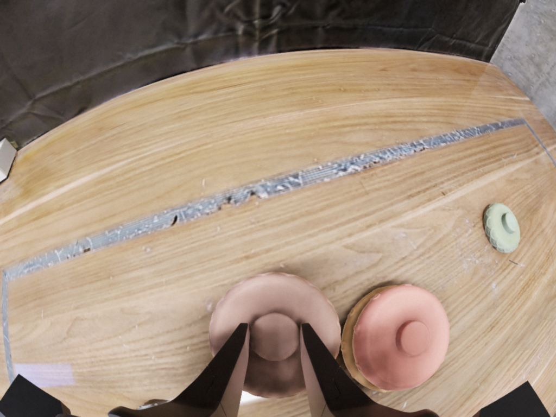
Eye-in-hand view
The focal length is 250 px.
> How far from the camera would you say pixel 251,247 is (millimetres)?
It's roughly 216 mm from the lens.
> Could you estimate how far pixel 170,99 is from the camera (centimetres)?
31.6 cm or so.
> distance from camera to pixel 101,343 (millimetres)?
About 166 mm.
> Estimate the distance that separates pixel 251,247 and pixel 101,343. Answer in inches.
That's roughly 7.0 in.
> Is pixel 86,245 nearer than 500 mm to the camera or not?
Yes.
